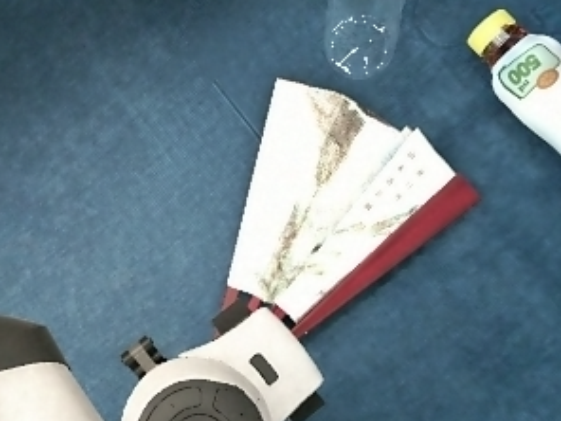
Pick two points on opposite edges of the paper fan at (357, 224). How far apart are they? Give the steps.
True size ~ 15.7 cm
Edge pixels: (248, 197), (427, 242)
Apparent size = sqrt((427 - 248)**2 + (242 - 197)**2) = 185 px
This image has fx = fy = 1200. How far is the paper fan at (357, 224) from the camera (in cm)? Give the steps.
Distance from the camera = focal length * true size / apparent size = 1200 * 15.7 / 185 = 101.8 cm
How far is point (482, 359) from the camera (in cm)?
101.1
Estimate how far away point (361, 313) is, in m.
1.033
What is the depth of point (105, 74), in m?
1.105
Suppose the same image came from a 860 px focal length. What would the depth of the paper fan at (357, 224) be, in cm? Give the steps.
Distance from the camera = focal length * true size / apparent size = 860 * 15.7 / 185 = 73.0 cm
